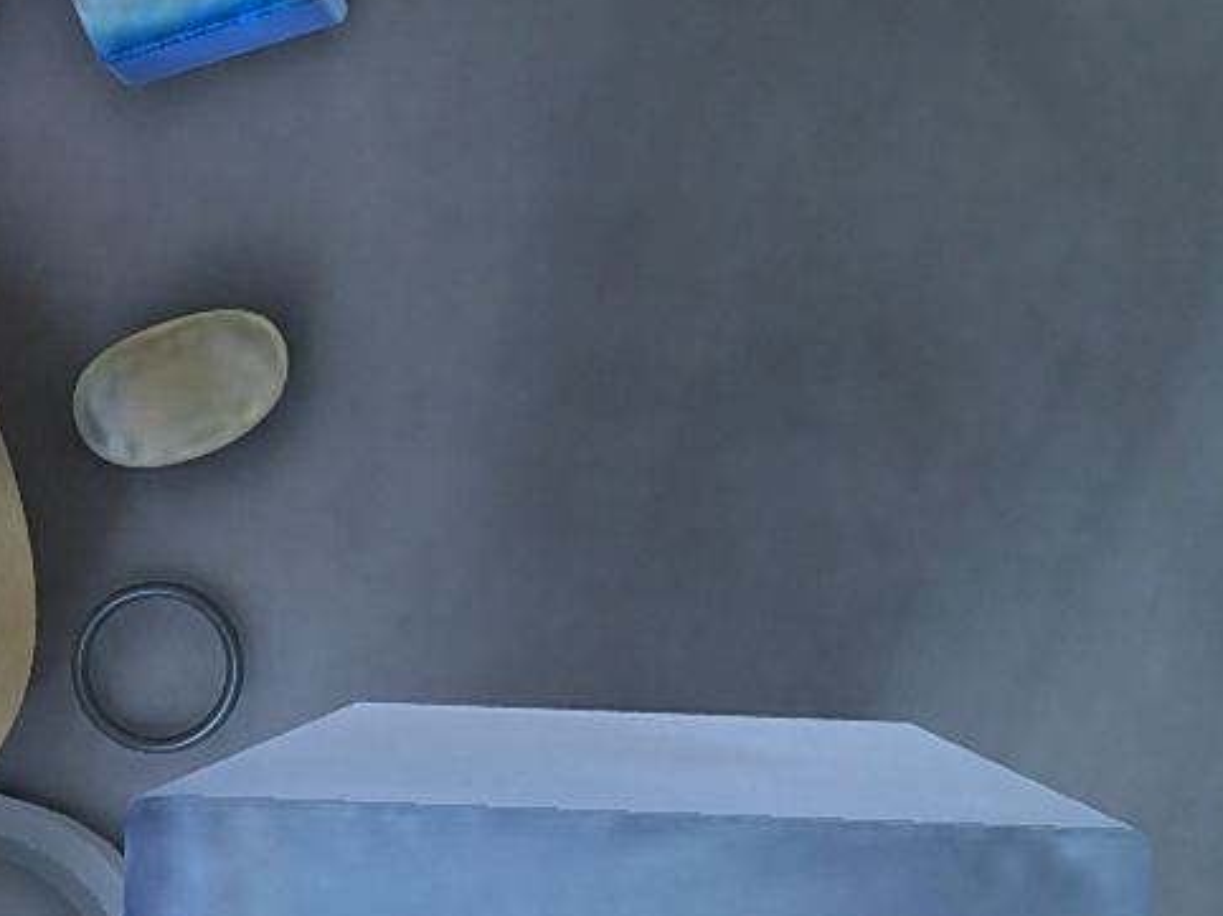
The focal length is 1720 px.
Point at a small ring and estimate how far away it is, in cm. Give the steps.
Pixel: (140, 744)
Edges: (157, 581), (157, 753)
Span in the image = 753 − 581 = 172 px
Physical span ≈ 2.5 cm
Distance from the camera = focal length × physical span ÷ span in the image = 1720 × 2.5 ÷ 172 = 25.0 cm
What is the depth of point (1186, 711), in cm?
25.2
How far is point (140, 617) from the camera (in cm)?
25.5
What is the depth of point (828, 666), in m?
0.253
